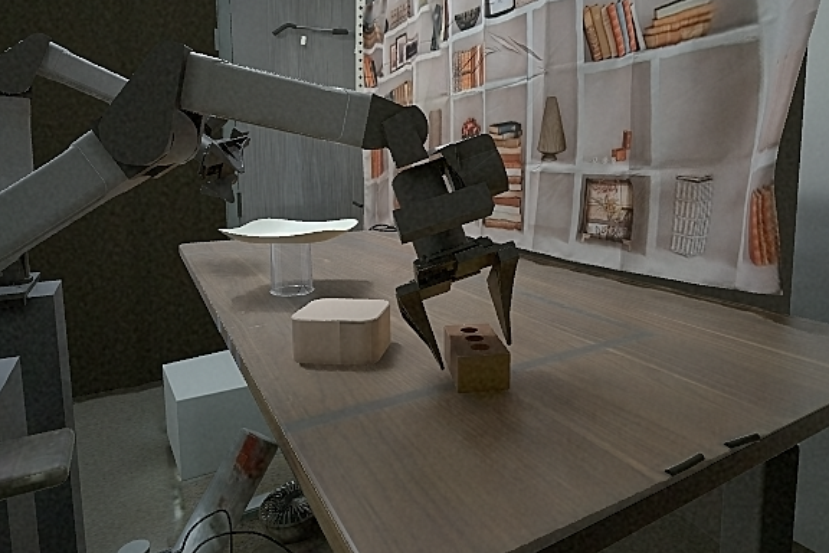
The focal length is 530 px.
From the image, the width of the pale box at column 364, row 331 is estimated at 115 millimeters.
